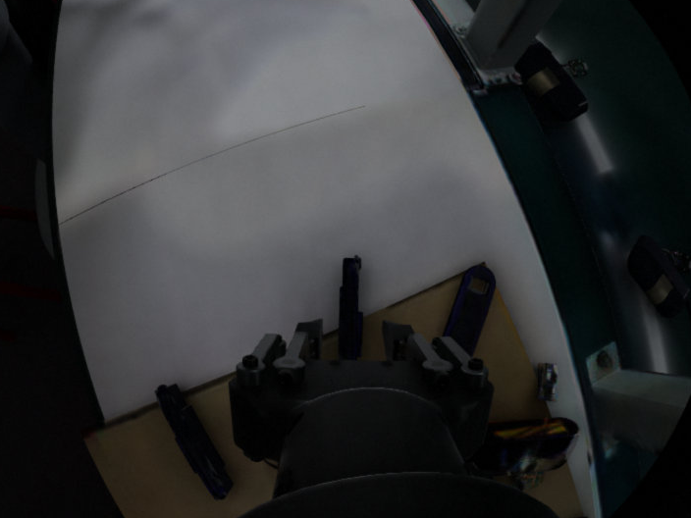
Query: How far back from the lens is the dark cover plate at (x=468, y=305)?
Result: 26.2 cm
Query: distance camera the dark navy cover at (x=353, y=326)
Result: 23.9 cm
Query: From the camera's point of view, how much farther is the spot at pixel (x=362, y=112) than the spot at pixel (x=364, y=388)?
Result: 19.8 cm
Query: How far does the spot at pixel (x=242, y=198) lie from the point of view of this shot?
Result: 27.9 cm
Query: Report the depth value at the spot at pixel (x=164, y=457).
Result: 24.3 cm
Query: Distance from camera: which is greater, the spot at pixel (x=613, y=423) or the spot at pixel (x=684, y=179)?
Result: The spot at pixel (x=684, y=179)
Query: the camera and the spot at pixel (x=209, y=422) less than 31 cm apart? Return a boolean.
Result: True
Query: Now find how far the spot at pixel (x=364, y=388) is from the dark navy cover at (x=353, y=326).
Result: 14.5 cm
